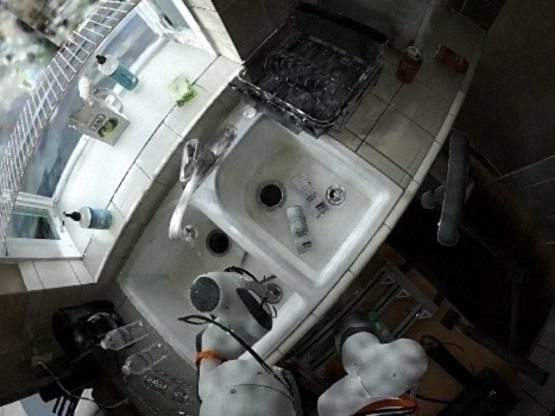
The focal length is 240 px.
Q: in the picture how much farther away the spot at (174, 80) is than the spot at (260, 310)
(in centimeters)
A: The gap is 23.3cm.
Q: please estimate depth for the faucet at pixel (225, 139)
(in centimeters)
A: It's roughly 69.2cm from the lens.
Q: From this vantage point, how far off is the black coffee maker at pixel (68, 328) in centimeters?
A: The depth is 47.2cm.
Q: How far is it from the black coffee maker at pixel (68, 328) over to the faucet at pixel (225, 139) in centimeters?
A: I get 78.2cm.
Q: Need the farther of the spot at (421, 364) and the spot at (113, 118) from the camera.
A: The spot at (113, 118) is farther.
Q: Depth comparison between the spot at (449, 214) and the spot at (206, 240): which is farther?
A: The more distant is the spot at (206, 240).
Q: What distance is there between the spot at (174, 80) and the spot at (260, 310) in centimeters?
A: ~70.6cm
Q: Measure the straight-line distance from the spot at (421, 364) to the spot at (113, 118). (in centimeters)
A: Somewhere around 101.5cm.
